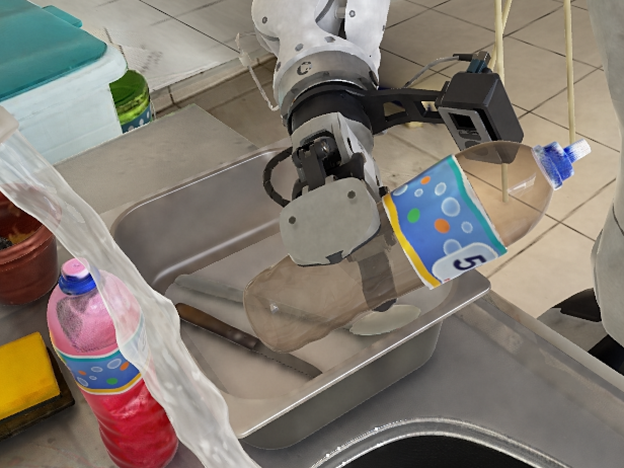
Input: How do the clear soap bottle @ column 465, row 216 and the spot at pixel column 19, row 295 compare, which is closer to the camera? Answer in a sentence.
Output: The clear soap bottle @ column 465, row 216 is nearer.
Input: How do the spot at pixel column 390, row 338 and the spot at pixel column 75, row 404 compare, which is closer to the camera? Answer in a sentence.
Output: The spot at pixel column 390, row 338 is nearer.
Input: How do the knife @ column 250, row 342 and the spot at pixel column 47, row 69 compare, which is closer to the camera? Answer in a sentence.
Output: The knife @ column 250, row 342 is nearer.
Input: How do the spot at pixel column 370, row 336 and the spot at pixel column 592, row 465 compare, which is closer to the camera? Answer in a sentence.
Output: The spot at pixel column 592, row 465 is nearer.
